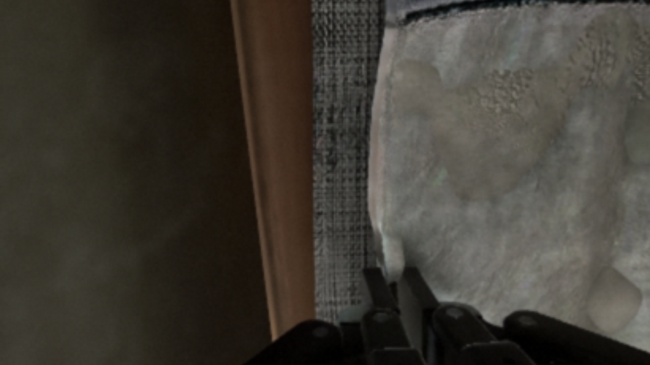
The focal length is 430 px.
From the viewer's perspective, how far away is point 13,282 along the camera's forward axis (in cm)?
15.0

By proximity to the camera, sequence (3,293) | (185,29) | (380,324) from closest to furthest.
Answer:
(380,324)
(3,293)
(185,29)

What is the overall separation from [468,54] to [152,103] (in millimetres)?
195

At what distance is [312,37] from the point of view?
0.17 metres

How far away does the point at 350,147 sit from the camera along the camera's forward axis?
0.17 metres

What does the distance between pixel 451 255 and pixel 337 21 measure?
0.331 feet

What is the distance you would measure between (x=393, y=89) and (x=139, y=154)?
0.517 ft

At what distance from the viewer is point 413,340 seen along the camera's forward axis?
0.14 meters

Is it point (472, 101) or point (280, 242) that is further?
point (280, 242)

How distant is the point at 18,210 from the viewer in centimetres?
15.4

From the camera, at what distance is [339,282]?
18.7 cm

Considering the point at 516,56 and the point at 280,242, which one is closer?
the point at 516,56

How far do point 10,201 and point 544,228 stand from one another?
19.7 cm

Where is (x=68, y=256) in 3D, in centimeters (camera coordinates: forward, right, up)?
(18.0, -10.7, -3.1)

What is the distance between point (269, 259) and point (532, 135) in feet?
0.39

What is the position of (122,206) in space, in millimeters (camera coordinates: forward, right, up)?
(225, -106, -12)

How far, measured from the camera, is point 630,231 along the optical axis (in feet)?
0.56

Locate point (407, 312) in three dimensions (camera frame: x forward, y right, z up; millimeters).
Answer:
(151, 29, -46)

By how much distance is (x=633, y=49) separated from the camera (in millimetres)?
158

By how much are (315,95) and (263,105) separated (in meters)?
0.02

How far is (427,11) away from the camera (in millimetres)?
156

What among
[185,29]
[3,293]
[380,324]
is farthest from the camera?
[185,29]

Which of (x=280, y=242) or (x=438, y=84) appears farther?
(x=280, y=242)
